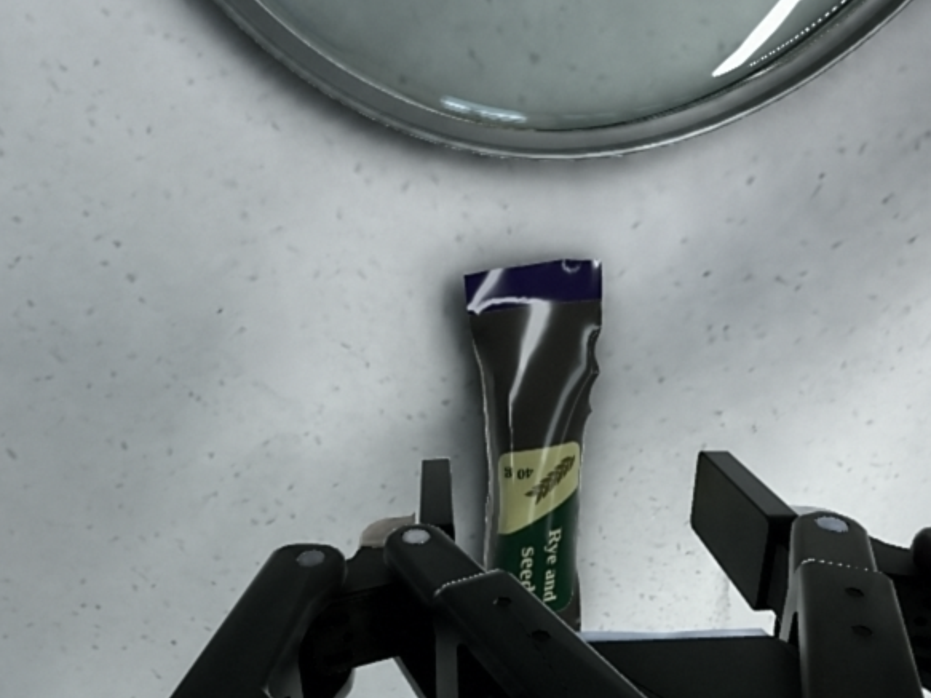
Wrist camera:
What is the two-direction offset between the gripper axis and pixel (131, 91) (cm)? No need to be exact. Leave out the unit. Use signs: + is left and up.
[+13, +10]

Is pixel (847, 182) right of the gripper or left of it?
right

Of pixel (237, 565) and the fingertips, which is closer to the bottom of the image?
pixel (237, 565)

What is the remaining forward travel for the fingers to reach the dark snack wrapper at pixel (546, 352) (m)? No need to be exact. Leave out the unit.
0.06

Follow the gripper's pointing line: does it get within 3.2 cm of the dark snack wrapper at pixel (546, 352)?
yes

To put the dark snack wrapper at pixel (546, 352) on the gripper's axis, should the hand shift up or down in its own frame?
up

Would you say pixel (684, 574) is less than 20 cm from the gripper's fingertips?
yes

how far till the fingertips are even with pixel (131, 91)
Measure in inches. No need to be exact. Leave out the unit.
3

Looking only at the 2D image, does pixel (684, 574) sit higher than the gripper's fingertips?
no

